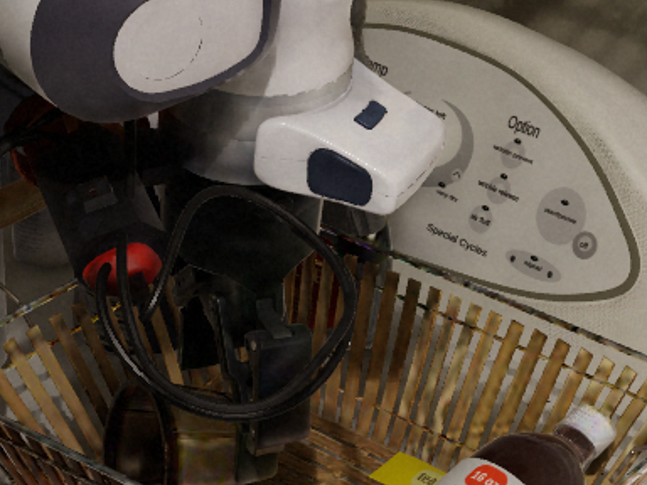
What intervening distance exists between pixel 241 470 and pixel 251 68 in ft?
0.729

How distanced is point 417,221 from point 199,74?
463mm

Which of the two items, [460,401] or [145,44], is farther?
[460,401]

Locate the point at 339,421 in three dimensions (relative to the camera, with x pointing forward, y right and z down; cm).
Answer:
(115.3, 0.9, 10.1)

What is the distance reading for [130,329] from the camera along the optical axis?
2.736 feet

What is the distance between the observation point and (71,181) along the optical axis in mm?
897

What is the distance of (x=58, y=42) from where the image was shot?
0.794 metres

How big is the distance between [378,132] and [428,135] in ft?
0.088

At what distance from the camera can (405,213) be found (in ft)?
4.204

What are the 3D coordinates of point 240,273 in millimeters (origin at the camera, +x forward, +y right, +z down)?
(945, -38, 14)

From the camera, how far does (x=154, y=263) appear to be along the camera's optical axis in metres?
0.867

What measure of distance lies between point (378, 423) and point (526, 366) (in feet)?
0.331

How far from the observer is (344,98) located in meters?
0.912

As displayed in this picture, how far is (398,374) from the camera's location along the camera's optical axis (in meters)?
1.131

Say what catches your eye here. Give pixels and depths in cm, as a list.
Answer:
- small yellow box [408,474]: 109.9 cm

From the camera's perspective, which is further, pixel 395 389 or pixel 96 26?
pixel 395 389

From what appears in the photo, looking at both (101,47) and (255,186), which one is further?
(255,186)

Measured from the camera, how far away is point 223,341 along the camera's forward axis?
974 millimetres
